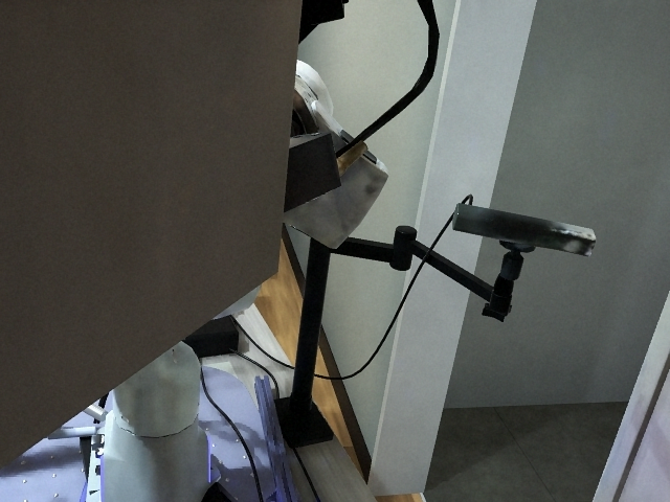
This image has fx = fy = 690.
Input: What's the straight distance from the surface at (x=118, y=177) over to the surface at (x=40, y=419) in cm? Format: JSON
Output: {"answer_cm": 6.7}
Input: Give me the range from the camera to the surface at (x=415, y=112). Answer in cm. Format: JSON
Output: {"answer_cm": 184.4}
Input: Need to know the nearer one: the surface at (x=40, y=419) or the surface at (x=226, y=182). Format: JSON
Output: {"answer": "surface at (x=40, y=419)"}
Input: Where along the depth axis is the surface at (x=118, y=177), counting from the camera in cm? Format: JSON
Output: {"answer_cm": 18.2}
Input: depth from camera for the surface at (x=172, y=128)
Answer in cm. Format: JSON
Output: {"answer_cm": 19.7}
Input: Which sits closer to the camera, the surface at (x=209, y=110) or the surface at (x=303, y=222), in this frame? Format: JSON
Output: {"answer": "surface at (x=209, y=110)"}
